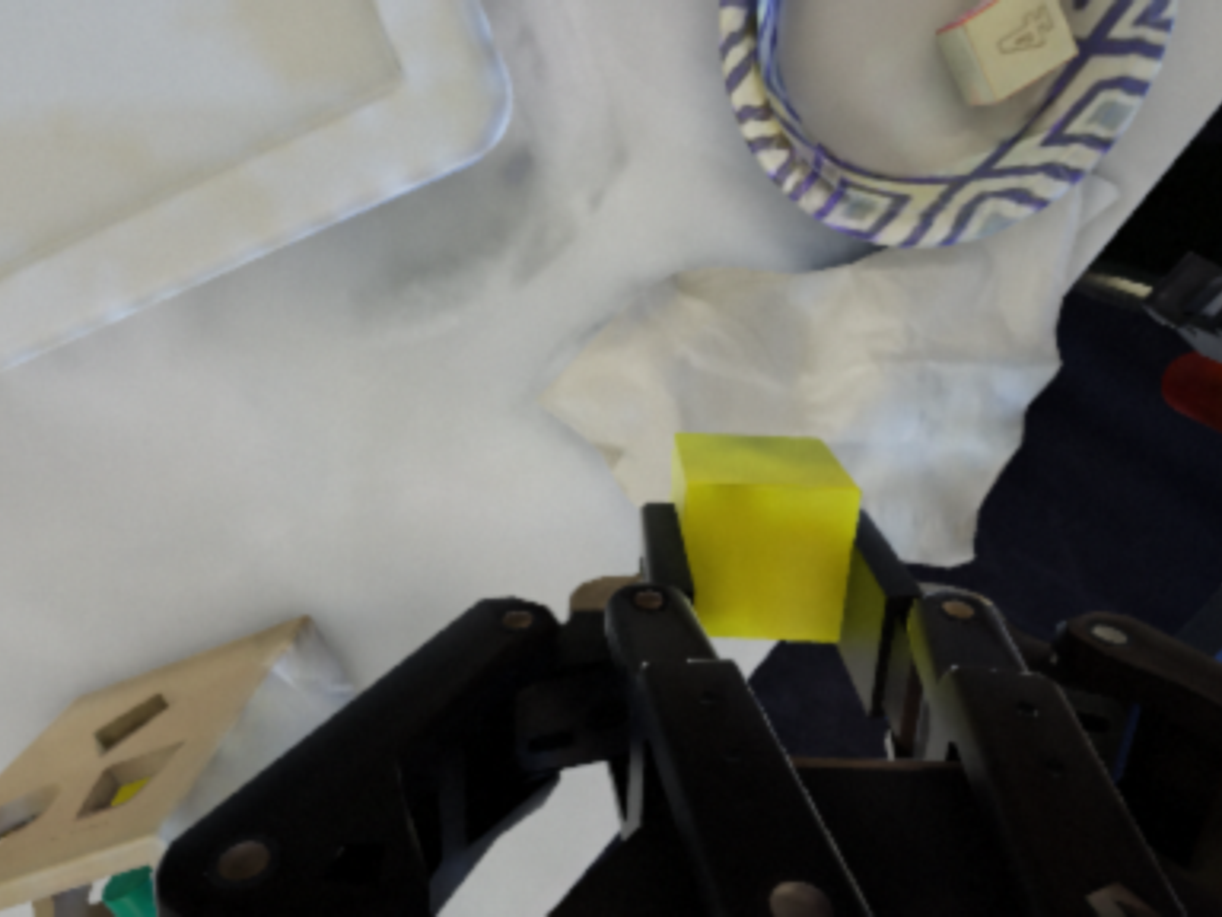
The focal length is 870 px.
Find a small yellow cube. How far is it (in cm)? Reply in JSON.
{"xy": [749, 488], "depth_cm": 14.7}
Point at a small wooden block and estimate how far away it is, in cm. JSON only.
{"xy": [997, 68], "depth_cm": 30.0}
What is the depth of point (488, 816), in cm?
11.4
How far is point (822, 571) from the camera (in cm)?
15.2
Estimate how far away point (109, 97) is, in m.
0.24
